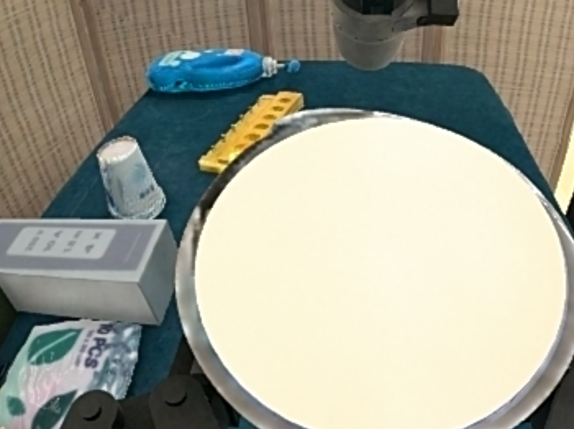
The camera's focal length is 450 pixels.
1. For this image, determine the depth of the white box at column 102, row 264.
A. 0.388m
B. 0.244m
A
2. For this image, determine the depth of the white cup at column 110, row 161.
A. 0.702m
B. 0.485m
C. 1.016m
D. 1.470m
B
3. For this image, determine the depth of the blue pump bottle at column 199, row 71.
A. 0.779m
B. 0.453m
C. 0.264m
A
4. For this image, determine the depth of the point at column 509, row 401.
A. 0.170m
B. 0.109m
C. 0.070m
C
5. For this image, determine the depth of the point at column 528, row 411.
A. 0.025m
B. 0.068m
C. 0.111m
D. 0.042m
B
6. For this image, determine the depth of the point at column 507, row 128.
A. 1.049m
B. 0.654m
B
